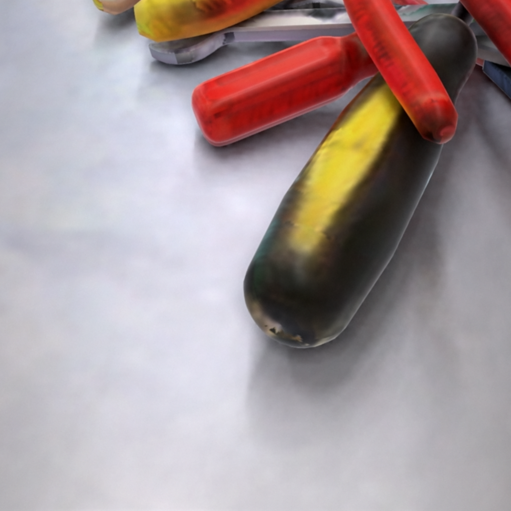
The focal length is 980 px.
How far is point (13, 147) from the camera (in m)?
0.313
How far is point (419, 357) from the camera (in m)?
0.249
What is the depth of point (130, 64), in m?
0.340
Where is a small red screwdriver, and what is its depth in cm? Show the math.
Location: (309, 70)
Endpoints: (271, 54), (296, 116)
Span in the image = √((296 − 271)² + (116 − 54)²) = 67 px
Real span ≈ 2.1 cm
Distance from the camera = focal length × real span ÷ span in the image = 980 × 2.1 ÷ 67 = 30.7 cm
